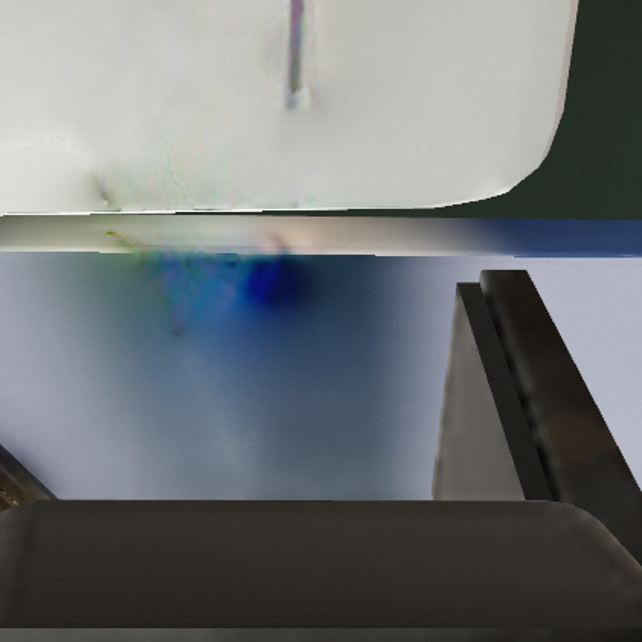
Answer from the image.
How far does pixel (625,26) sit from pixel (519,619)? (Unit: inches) 47.1in
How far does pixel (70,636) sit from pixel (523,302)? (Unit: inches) 3.7in
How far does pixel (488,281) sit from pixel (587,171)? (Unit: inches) 45.7in
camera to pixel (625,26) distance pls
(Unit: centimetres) 118.8cm
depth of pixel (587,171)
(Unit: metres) 1.264m
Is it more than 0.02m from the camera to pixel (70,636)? yep
